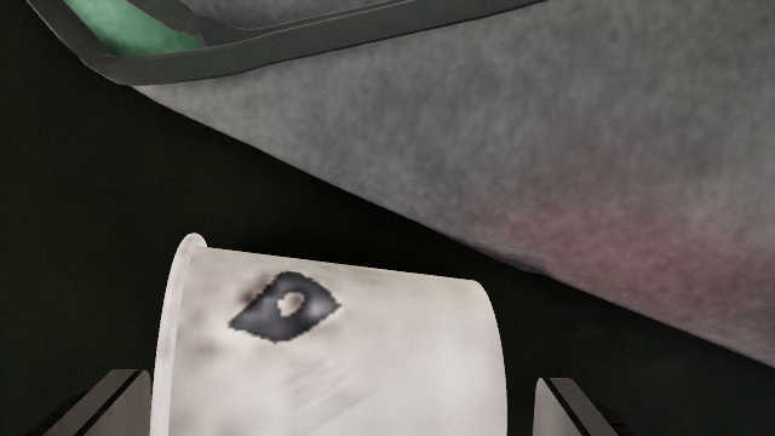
The end effector points straight at the surface at (147, 34) after shifting 5.4 centimetres to the left and 8.8 centimetres up.
Getting the TCP in line with the surface at (481, 213) takes 3.5 centimetres to the right and 4.2 centimetres up.
Relative to the gripper's fingertips, the surface at (342, 148) is positioned 0.1 centimetres to the left, 5.8 centimetres up and 2.3 centimetres forward.
Depth-wise, along the approach, the surface at (147, 34) lies in front of the fingers by 4.0 centimetres.
From the viewpoint of this photo, the surface at (481, 213) is 16.3 centimetres away.
